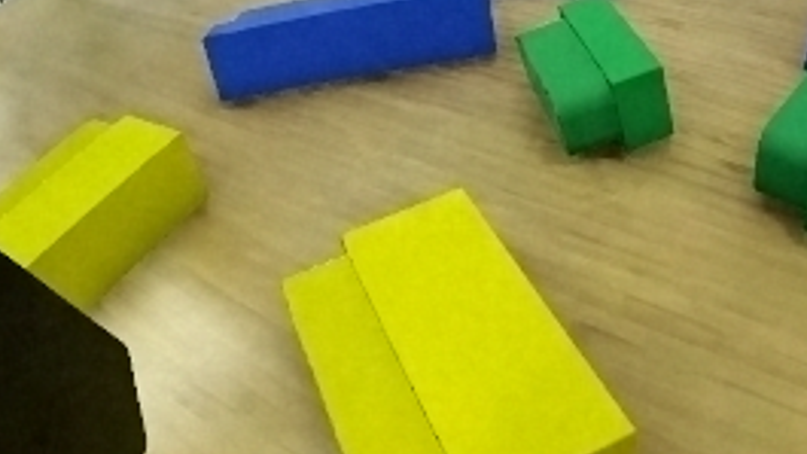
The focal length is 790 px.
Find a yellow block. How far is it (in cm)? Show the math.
Pixel: (412, 306)
Edges: (338, 441), (562, 329)
Span in the image = √((562 − 338)² + (441 − 329)²) = 250 px
Real span ≈ 5.8 cm
Distance from the camera = focal length × real span ÷ span in the image = 790 × 5.8 ÷ 250 = 18.3 cm
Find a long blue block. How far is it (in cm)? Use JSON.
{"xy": [421, 19], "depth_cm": 32.8}
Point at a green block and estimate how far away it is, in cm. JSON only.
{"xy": [601, 74], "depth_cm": 26.7}
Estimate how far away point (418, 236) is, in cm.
21.5
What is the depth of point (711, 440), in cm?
19.1
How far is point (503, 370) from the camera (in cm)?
17.7
